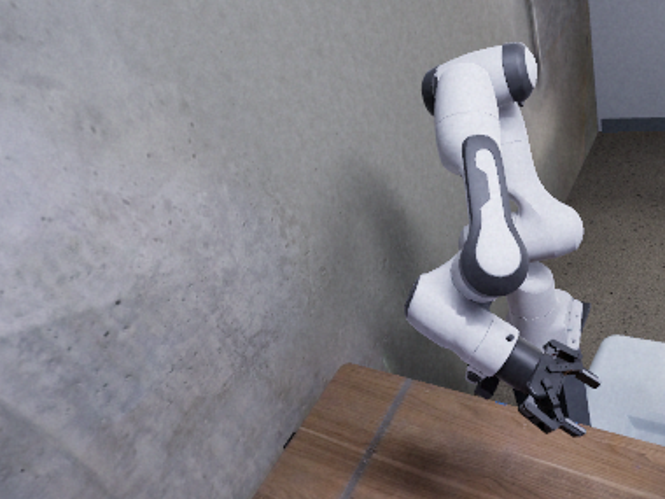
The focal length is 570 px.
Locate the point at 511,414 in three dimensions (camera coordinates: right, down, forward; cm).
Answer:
(40.6, 37.1, 122.3)

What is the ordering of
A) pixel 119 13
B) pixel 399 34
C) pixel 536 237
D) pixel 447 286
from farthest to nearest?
pixel 399 34
pixel 536 237
pixel 119 13
pixel 447 286

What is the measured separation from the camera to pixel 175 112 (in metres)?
1.093

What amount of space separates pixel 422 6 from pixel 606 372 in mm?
1285

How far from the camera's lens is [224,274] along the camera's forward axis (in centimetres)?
121.8

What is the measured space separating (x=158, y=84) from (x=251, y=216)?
32.4 cm

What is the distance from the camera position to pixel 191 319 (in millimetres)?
1165

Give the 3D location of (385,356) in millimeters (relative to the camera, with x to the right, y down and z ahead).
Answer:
(171, 333, 1740)

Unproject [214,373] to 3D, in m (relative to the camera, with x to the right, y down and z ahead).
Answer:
(-0.243, 0.263, 1.223)

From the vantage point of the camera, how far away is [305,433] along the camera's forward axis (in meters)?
1.411

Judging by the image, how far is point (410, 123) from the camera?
1.712 metres

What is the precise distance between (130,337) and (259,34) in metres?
0.665

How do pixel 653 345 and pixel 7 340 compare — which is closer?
pixel 7 340

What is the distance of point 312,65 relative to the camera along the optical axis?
1.358 m

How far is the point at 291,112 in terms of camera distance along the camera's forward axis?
1.321m

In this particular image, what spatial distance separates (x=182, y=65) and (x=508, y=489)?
1.036m

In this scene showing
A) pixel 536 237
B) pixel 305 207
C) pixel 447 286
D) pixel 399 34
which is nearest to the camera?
pixel 447 286

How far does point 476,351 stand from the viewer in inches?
32.71

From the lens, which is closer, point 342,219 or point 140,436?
point 140,436

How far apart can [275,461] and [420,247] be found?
2.657 feet

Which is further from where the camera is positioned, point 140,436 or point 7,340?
point 140,436

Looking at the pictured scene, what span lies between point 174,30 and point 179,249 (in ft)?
1.305

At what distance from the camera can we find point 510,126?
1.077 meters
